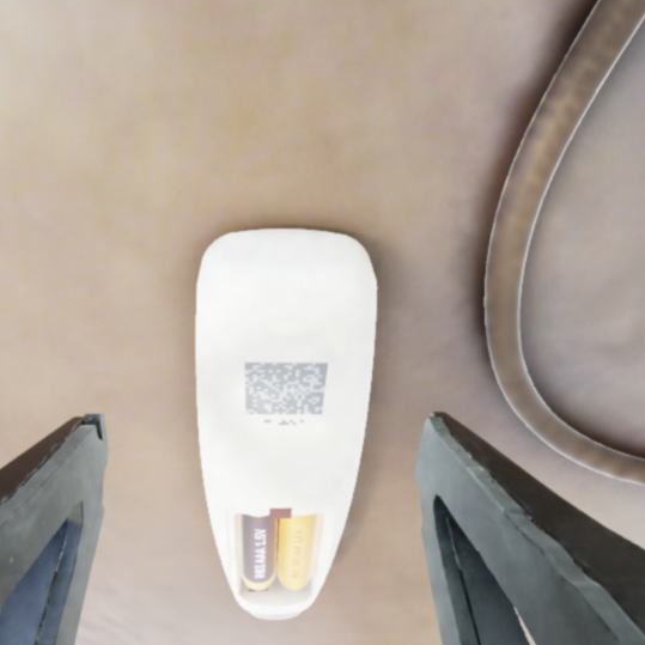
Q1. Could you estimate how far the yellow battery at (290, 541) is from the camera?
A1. 15.0 cm

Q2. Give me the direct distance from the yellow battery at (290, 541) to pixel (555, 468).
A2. 8.2 cm

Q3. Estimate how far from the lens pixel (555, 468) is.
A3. 16.5 cm

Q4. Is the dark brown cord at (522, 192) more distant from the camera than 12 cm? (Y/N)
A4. N

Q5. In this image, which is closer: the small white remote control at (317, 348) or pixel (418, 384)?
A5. the small white remote control at (317, 348)

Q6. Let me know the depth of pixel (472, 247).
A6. 11.1 cm

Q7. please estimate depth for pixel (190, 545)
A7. 17.9 cm

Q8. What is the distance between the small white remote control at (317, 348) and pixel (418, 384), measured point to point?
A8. 4.6 cm

